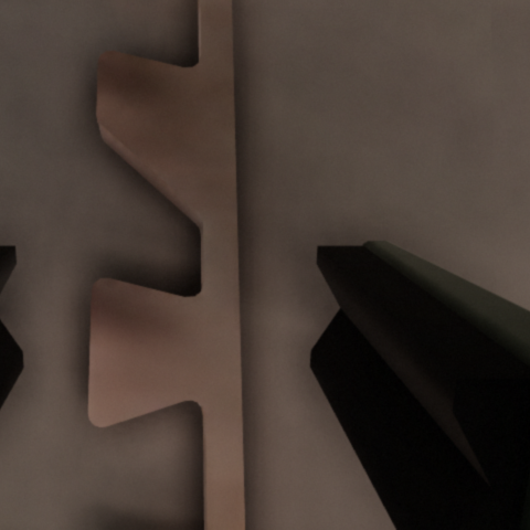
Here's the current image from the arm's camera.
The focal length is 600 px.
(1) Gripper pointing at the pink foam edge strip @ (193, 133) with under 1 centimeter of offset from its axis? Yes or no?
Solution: no
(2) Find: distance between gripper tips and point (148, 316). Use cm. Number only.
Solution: 0.8
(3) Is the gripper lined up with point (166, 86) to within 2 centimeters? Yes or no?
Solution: no
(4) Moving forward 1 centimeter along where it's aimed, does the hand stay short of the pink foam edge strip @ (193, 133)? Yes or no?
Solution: yes
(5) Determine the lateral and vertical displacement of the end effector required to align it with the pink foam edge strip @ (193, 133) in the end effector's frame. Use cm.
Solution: right by 0.5, up by 2.7
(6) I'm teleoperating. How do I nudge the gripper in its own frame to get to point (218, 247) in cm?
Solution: right by 0.9, up by 0.7, forward by 1.1
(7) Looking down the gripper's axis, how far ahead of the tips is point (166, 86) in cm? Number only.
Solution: 2.6
